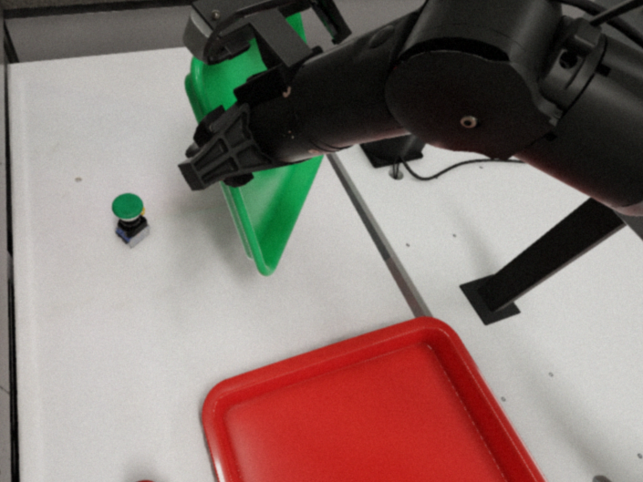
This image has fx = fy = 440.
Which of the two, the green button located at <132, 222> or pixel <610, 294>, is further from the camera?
Pixel <610, 294>
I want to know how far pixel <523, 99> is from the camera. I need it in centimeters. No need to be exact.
18 centimeters
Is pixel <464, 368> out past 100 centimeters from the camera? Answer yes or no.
No
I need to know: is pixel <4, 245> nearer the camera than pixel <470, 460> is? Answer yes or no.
Yes
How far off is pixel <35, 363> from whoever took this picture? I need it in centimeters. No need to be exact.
45 centimeters
